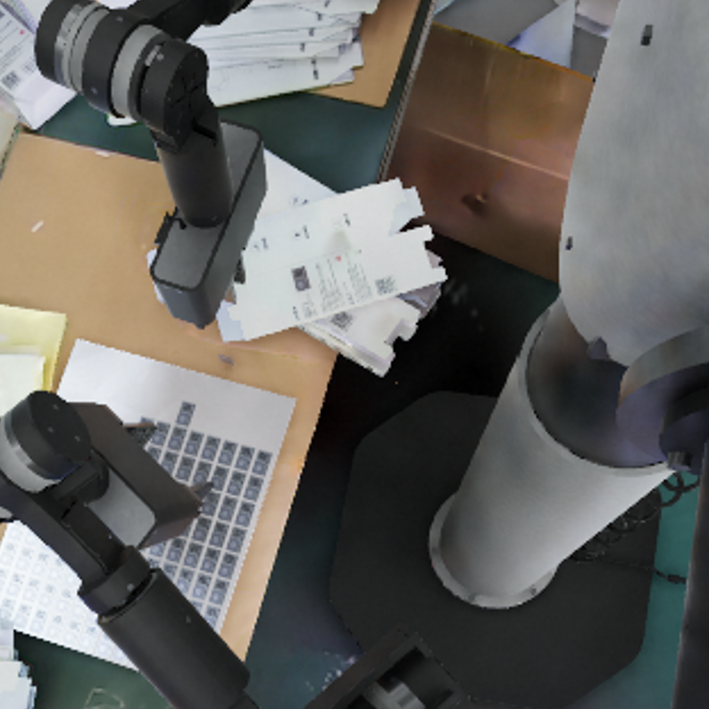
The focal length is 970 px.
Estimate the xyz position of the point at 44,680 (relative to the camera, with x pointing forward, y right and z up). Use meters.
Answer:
(0.878, -0.304, -0.318)

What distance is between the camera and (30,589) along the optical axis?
2.966 ft

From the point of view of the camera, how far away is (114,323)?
101.4 cm

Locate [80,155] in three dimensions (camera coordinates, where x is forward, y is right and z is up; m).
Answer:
(1.088, -0.304, 0.210)

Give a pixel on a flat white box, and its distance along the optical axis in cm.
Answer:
(355, 269), 100.8 cm

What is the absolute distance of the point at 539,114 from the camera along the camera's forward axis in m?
1.481

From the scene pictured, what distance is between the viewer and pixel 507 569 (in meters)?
1.321

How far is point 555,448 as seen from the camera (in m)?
0.856

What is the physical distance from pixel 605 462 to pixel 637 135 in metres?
0.465

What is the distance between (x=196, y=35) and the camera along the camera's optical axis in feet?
3.665

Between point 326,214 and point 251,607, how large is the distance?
405 mm

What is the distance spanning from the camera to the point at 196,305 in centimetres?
78.8

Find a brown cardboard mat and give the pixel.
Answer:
(69, 205)

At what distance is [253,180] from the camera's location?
81.9cm
